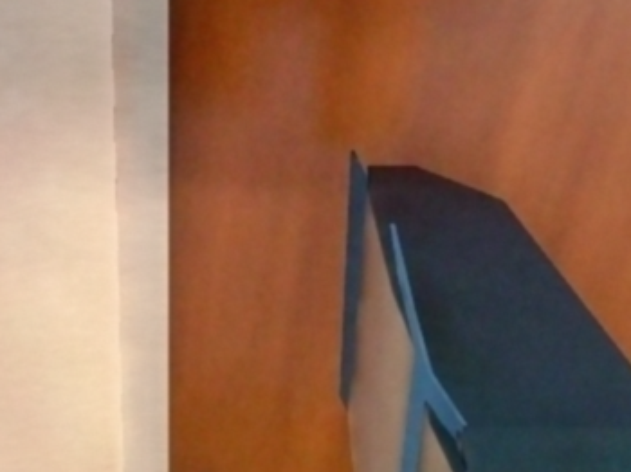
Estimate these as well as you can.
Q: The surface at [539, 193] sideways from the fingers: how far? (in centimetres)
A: 4cm to the right
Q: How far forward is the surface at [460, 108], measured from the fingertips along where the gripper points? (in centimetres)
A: Roughly 2cm
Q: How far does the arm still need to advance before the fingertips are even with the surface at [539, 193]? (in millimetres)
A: Roughly 23mm
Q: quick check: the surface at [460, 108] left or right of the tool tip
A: Right
